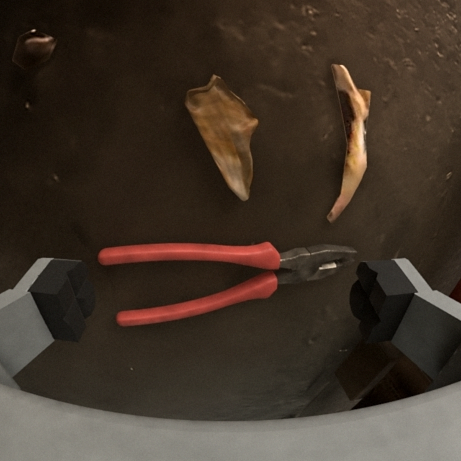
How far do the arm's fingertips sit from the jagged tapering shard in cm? ~12.1 cm.
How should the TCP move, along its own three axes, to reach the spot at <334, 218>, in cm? Right by 8.9 cm / down by 5.2 cm / forward by 14.0 cm.
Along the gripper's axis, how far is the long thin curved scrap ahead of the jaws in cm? ~14.0 cm.
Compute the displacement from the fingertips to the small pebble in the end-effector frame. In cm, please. Left by 10.9 cm / up by 8.2 cm / forward by 9.4 cm.
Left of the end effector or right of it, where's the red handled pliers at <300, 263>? Right.
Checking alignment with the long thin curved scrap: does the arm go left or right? Right.
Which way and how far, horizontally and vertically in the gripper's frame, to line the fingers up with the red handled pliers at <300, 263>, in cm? Right by 6.1 cm / down by 8.6 cm.
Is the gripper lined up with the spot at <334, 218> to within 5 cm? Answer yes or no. No.
